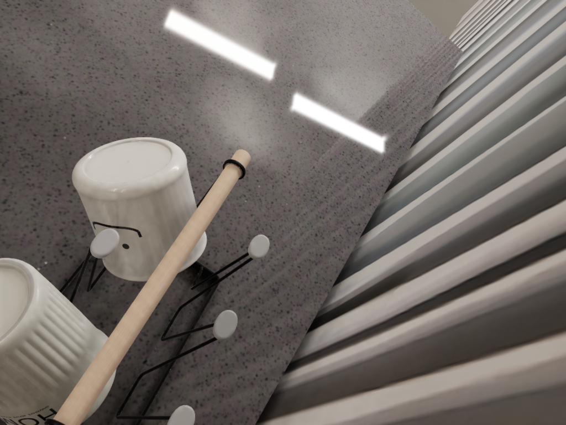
Operator: The black wire cup rack located at (87, 395) closer than the point at (258, 414)? True or false?
Robot: true
Operator: Straight-line distance, the point at (258, 414) to the point at (161, 371) (inches)? Digits only.
Robot: 4.3
Operator: By what amount is the point at (292, 6) deeper than the point at (57, 36) (inches)? Digits only.
Robot: 10.2
Operator: If you measured straight from the point at (185, 186) to the black wire cup rack located at (87, 395) with a ruler, what would you get (inches)? Digits only.
Robot: 7.1
Operator: Could you figure out which of the point at (161, 371) and the point at (185, 186) is farther away?
Robot: point at (161, 371)
Operator: What's the distance to the point at (540, 254) from the camera position (inches)? Digits only.
Robot: 13.3
Operator: Need depth of the point at (183, 310) from the camera. [inches] Digits only.
Robot: 20.5
Operator: Please determine how far apart the point at (183, 310) and the point at (292, 6) are. [inches] Digits only.
Robot: 22.6
